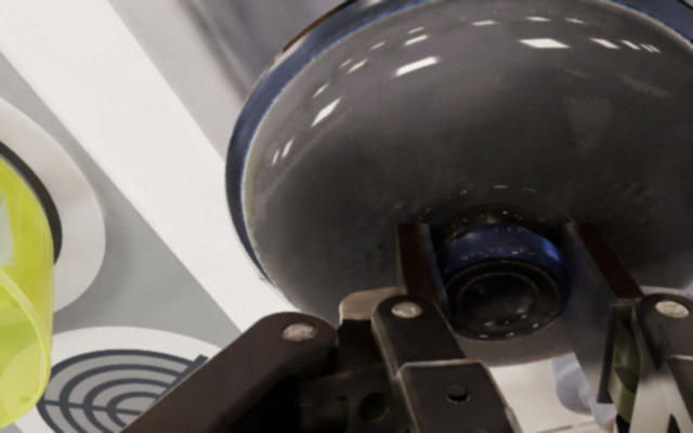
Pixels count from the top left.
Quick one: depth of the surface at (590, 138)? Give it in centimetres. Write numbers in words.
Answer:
Fifteen centimetres
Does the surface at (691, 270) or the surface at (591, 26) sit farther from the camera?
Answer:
The surface at (691, 270)
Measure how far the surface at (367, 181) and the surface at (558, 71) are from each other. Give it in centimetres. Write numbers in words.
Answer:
Four centimetres
